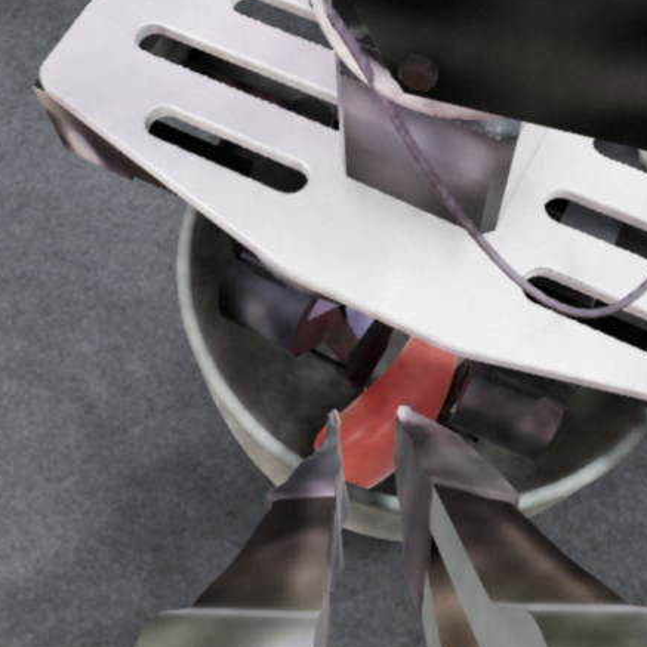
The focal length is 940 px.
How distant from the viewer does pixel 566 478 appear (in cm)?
17.3

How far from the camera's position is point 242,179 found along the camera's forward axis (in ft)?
0.511

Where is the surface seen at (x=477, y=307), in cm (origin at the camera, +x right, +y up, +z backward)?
(2.4, 0.3, -14.5)

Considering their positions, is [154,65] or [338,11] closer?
[338,11]

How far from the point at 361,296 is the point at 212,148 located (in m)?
0.049

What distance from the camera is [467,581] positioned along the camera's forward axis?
0.388 ft

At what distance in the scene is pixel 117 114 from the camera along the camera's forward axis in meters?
0.162

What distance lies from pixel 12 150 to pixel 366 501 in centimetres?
20.0

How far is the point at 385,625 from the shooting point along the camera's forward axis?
25.6cm

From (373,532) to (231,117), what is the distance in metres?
0.093

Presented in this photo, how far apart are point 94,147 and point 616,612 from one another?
0.128 metres

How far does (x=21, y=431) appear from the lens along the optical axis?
274 millimetres

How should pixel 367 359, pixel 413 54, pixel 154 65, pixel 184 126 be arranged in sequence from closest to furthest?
pixel 413 54
pixel 154 65
pixel 367 359
pixel 184 126

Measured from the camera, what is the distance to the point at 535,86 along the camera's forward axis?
0.285 feet

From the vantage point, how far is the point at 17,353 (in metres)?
0.283

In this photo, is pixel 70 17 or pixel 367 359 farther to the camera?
pixel 70 17

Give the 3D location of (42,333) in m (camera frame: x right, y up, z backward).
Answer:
(-0.086, -0.003, -0.286)

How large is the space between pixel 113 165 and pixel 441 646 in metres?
0.108

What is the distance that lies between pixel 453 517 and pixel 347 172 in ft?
0.194

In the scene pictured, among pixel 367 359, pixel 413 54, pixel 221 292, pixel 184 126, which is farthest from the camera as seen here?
pixel 184 126

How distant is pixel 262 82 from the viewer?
0.181 meters

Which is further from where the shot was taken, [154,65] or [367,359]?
[367,359]

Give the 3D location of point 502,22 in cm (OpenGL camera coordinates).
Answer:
(1.6, 2.6, -8.1)
